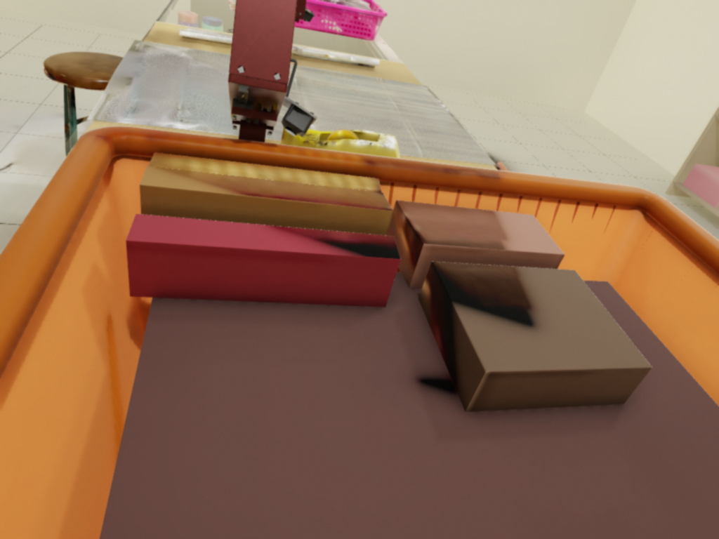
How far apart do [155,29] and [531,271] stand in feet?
3.606

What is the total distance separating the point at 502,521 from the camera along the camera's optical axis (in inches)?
10.18

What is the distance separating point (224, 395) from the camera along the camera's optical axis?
0.937ft

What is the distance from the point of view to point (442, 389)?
324mm

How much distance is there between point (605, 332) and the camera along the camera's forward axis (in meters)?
0.348

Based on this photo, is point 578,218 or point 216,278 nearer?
point 216,278

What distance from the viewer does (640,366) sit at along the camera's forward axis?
1.068 ft

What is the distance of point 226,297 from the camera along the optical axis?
348 mm

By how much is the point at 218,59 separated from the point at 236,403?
94.5cm

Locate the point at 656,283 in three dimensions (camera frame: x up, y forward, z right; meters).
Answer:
(-0.014, 0.484, 0.285)

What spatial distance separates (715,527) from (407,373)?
0.622 ft

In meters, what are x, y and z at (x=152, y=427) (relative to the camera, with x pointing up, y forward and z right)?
(-0.081, 0.261, -0.107)

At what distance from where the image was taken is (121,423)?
0.325 metres

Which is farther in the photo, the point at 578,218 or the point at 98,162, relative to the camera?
the point at 578,218

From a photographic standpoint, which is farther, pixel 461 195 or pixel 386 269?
pixel 461 195

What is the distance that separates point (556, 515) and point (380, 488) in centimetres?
9.6

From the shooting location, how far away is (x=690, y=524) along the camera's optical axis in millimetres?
280
